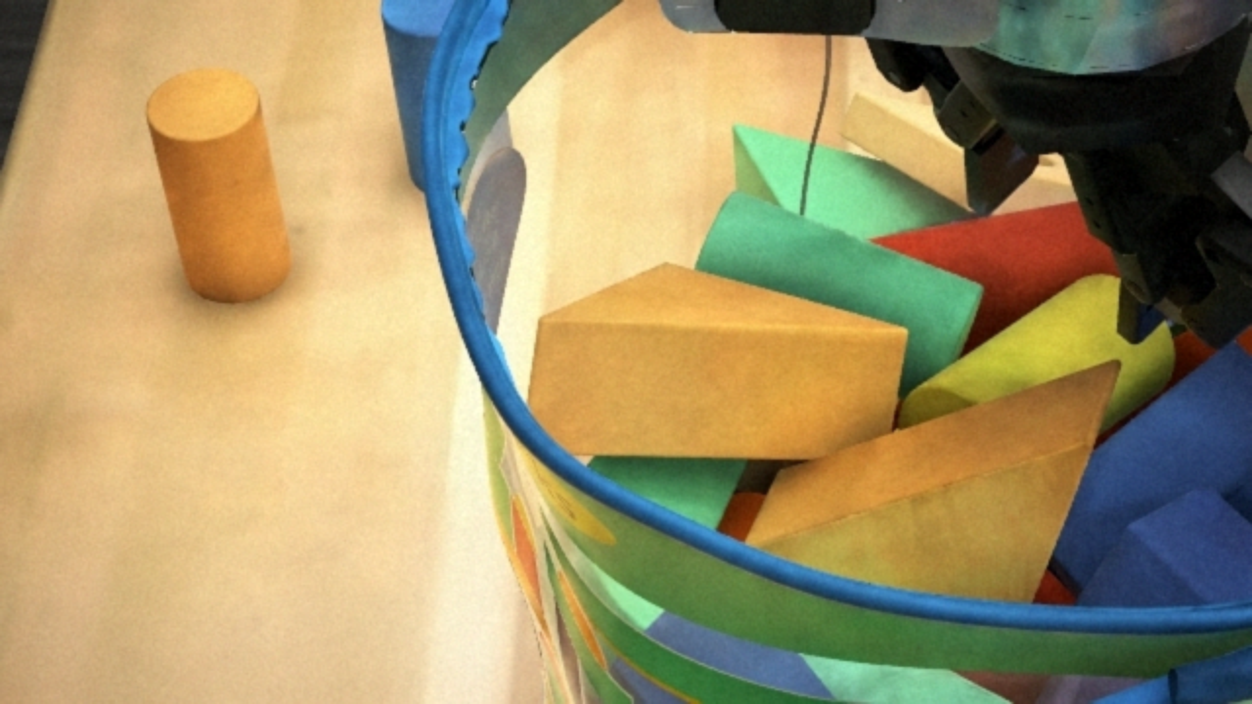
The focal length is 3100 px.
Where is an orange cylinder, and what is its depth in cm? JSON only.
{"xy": [225, 253], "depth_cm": 105.4}
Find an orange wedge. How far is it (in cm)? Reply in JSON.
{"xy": [724, 382], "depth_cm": 80.4}
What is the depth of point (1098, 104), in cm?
63.5
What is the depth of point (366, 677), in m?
0.947
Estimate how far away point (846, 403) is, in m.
0.817
